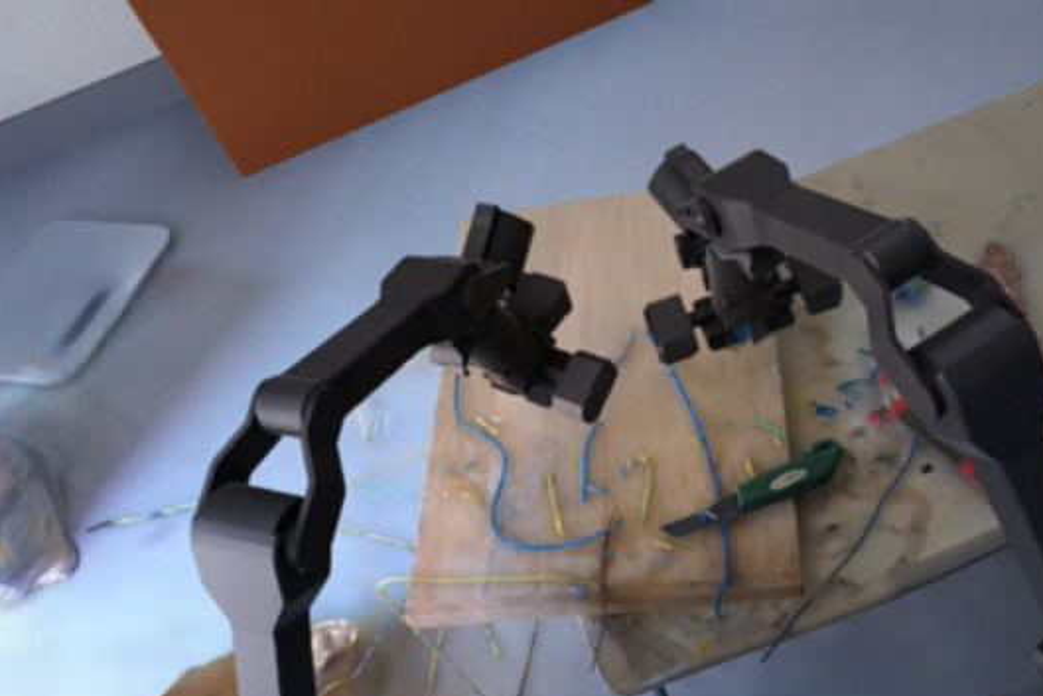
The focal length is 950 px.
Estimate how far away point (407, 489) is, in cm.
162.1
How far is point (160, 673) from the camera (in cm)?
149.9
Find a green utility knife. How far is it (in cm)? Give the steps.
Position in the image: (789, 484)
Edges: (678, 538), (843, 451)
Apparent span = sqrt((843 - 678)**2 + (538 - 451)**2) = 187 px
Real span ~ 18.8 cm
Depth = focal length * real span / apparent span = 950 * 18.8 / 187 = 95.5 cm
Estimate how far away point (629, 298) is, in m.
1.135
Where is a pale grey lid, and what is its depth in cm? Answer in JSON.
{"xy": [73, 296], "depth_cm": 207.5}
